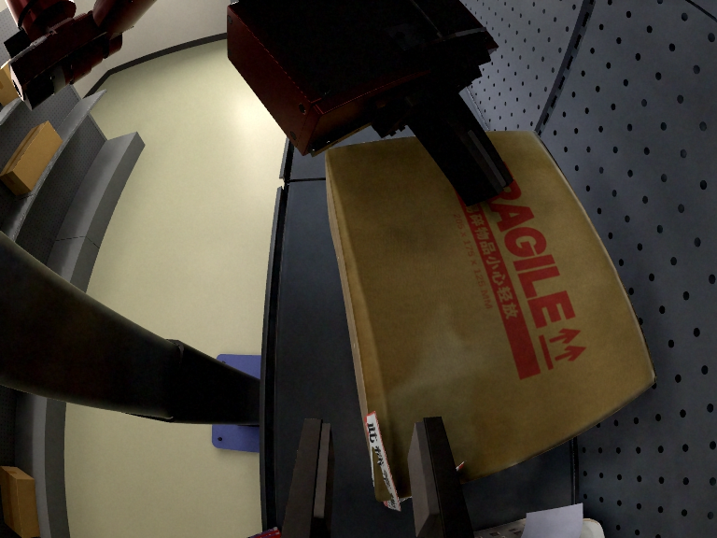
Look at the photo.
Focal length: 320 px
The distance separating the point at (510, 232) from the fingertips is 139 mm.
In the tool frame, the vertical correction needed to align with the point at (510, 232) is 51 mm up.
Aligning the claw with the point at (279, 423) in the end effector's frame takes 72 mm left and 114 mm down.
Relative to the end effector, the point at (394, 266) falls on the right.
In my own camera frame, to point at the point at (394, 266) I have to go up.
